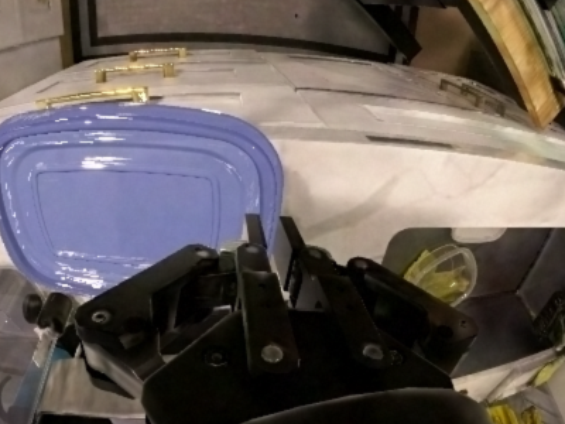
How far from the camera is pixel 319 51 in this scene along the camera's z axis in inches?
42.86

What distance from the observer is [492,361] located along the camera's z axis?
0.66 meters

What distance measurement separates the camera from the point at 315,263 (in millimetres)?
125

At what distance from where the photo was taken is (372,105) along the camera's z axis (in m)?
0.45

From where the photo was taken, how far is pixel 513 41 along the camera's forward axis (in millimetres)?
415

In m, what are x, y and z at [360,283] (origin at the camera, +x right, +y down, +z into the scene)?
(0.031, 0.027, 0.125)

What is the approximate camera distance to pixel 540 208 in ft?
1.15

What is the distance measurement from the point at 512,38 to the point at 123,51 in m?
1.09

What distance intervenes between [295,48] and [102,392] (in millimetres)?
1120

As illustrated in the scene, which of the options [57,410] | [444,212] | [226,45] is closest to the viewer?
[57,410]

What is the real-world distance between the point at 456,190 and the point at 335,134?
0.463 feet

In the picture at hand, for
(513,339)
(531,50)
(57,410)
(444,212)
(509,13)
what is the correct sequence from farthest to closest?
(513,339) > (531,50) > (509,13) > (444,212) > (57,410)

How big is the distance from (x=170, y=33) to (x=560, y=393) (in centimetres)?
166.3

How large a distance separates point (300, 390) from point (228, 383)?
17 millimetres

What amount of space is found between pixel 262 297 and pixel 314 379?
1.12 inches

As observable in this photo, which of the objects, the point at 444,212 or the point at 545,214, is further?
the point at 545,214

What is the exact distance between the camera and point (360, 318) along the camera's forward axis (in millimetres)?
93

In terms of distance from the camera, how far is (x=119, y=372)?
2.88 inches

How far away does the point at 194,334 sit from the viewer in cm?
36.3

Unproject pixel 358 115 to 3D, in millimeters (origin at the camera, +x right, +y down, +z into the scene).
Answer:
(95, -117, 396)

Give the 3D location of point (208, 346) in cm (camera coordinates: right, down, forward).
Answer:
(-1.8, 3.5, 8.0)

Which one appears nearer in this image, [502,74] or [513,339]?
[502,74]
